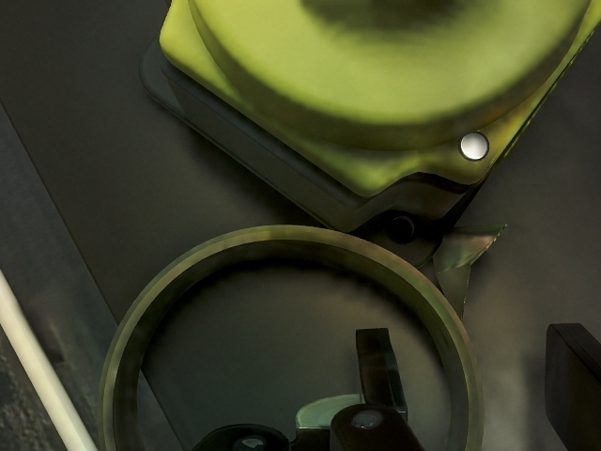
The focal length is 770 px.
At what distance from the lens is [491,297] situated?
0.621ft

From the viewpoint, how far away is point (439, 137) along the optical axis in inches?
5.52

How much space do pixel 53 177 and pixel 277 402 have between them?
80 mm

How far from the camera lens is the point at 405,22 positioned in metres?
0.133

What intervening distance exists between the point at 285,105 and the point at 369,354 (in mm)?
51

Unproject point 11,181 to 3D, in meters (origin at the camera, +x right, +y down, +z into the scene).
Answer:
(-0.401, -0.061, 1.065)

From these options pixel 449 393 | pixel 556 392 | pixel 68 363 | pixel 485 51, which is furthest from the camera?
pixel 68 363

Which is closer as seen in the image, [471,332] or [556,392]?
[556,392]

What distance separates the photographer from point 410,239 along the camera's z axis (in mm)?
185

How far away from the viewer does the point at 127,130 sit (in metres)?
0.198

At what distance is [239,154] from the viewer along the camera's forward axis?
0.608ft

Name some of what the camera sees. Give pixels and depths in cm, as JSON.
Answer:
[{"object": "tape roll", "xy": [364, 265], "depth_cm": 17.5}]

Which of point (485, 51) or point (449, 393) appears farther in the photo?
point (449, 393)

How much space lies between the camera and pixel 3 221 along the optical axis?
1057mm

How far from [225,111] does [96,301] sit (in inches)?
36.53

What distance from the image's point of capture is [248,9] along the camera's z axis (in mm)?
134

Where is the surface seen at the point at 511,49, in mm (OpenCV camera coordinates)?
(36, -30, 132)

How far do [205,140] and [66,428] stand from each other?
2.881 ft
